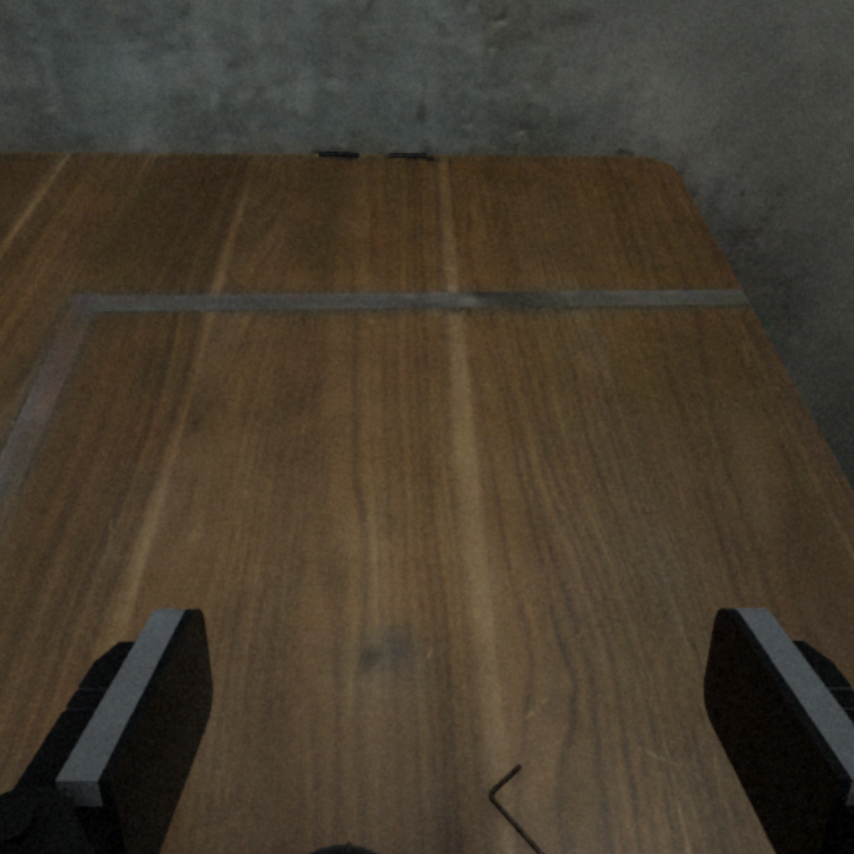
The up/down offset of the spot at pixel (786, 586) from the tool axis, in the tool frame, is 12.9cm down.
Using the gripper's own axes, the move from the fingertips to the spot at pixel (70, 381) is 23.0cm left, 5.9cm down and 33.5cm forward.
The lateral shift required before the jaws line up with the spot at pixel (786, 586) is 17.9cm right.
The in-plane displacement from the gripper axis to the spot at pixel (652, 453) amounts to 13.0cm right and 9.0cm down.
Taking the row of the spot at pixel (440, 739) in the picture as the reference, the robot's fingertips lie above it.
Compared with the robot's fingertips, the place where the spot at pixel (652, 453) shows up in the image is higher.
